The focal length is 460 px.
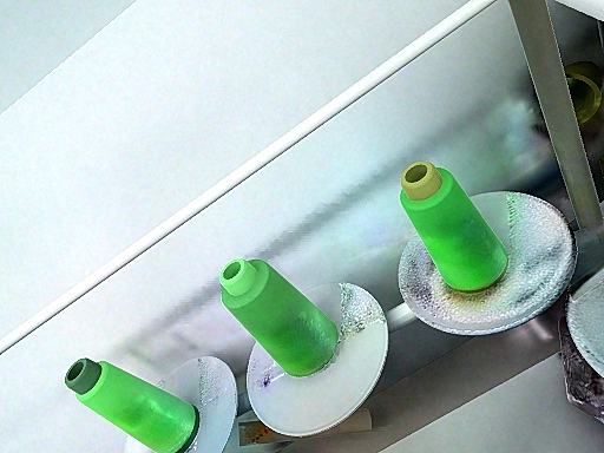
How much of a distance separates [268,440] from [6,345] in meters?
0.33

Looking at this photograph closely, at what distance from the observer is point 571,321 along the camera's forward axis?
337 millimetres

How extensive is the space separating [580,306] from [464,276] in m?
0.09

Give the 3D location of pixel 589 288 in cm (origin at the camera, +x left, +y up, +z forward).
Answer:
(-21.4, -4.6, 34.5)

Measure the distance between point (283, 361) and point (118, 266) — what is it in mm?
158

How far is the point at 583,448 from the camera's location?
1.441ft

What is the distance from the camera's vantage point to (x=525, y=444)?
0.47 metres

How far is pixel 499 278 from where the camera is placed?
34.9 cm

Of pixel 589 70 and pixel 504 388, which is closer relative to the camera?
pixel 589 70

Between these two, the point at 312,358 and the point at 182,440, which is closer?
the point at 312,358

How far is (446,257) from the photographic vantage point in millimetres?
333

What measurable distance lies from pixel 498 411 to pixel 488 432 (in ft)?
0.08

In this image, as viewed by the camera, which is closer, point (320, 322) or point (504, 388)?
point (320, 322)

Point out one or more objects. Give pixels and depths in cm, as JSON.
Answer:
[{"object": "green thread cone", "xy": [432, 195], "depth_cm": 30.3}, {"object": "tape roll", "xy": [579, 72], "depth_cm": 38.7}]

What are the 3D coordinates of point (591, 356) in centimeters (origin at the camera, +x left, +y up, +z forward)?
(-19.7, -8.9, 31.6)

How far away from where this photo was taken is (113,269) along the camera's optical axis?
0.28 m

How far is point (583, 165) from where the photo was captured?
0.31 m

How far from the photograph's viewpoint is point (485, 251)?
0.33 meters
